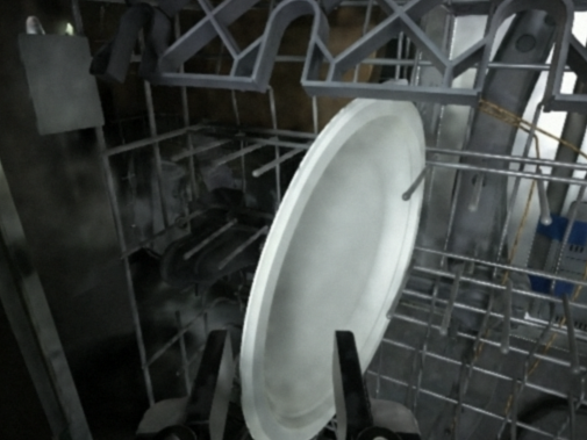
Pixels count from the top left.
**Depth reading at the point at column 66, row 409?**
About 7.4 inches.

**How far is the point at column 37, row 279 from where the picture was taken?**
About 6.7 inches.

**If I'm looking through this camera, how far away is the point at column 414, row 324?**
About 40.1 inches.

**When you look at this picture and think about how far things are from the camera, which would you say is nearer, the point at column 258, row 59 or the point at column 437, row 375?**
The point at column 258, row 59.

